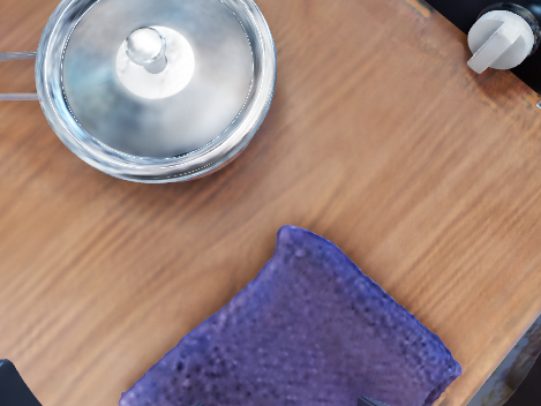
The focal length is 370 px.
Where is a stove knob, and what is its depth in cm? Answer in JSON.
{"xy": [500, 39], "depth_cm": 16.1}
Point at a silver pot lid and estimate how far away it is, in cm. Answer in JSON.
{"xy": [171, 43], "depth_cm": 15.4}
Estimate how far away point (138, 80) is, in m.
0.152
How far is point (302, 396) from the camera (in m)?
0.155
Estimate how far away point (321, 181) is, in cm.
18.0
